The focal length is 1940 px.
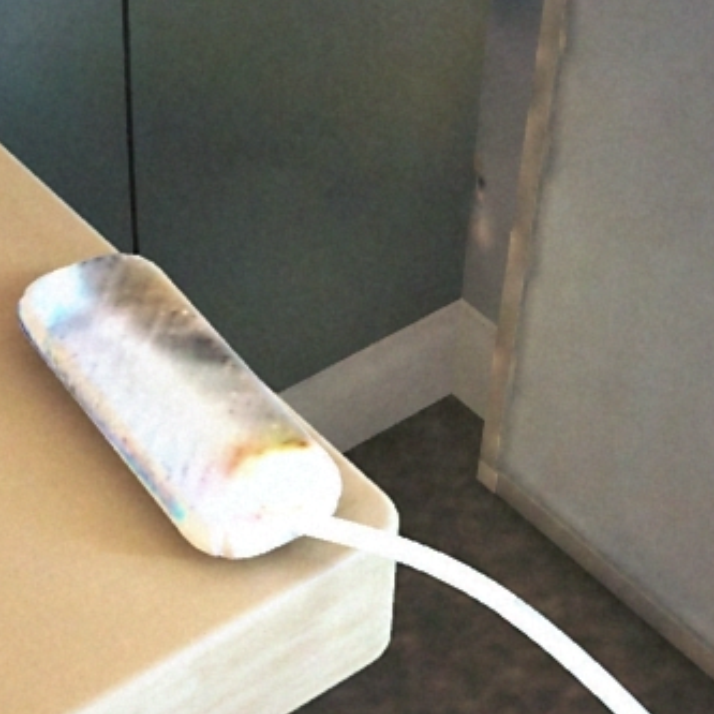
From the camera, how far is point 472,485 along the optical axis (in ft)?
5.00

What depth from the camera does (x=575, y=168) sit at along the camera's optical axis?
1.30 meters

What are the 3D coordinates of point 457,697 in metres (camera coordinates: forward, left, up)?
(1.368, -0.071, -0.241)

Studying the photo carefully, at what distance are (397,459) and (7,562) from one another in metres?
1.26

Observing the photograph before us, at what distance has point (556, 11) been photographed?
1.24m

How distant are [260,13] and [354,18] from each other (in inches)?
3.32

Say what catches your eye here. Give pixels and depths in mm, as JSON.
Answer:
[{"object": "white adapter", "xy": [174, 363], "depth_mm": 307}]

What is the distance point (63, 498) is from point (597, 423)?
111.2cm

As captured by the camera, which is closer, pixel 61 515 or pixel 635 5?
pixel 61 515

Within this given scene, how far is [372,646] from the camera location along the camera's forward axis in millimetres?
307

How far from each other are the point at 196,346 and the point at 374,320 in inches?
46.63

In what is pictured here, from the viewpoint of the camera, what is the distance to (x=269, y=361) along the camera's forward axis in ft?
4.71

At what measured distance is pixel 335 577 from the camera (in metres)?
0.29

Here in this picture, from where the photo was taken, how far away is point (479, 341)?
154.2 cm

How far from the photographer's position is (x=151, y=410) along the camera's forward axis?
0.982 ft

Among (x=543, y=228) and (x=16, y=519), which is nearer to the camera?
(x=16, y=519)

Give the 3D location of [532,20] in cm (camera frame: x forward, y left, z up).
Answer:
(134.2, -12.0, 23.0)
